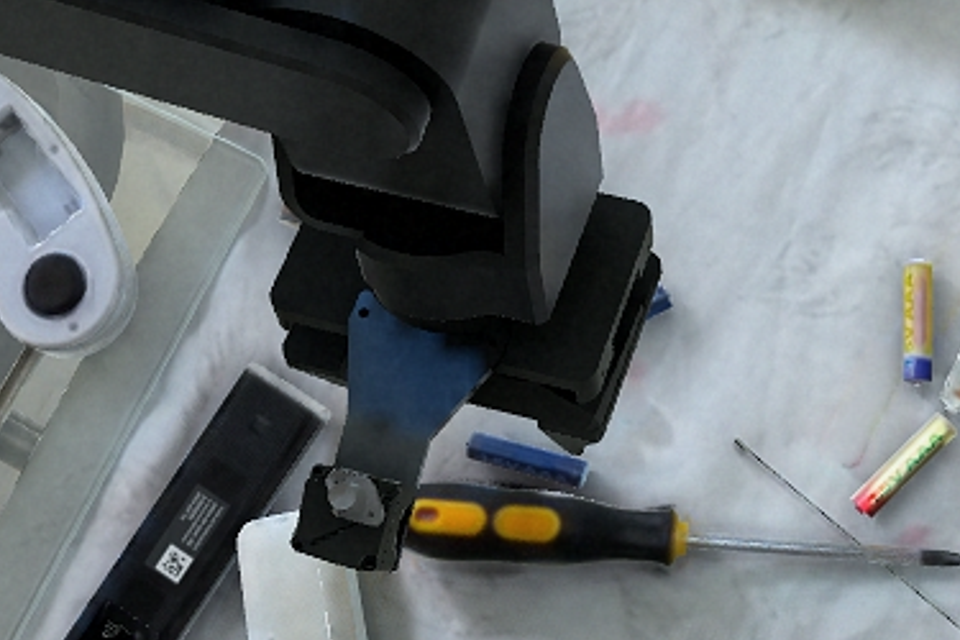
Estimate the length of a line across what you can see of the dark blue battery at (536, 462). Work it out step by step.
Actual size ≈ 4.5 cm
Edges: (466, 443), (585, 475)
Size in the image = √((585 - 466)² + (475 - 443)²) = 123 px
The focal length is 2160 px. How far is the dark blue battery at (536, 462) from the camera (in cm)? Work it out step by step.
Depth = focal length · actual size / size in the image = 2160 · 4.5 / 123 = 79.0 cm
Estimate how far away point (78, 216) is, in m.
0.797
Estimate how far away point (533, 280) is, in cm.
59.1
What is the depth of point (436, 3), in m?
0.500
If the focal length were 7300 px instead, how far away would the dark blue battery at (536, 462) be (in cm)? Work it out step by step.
Depth = focal length · actual size / size in the image = 7300 · 4.5 / 123 = 267.1 cm
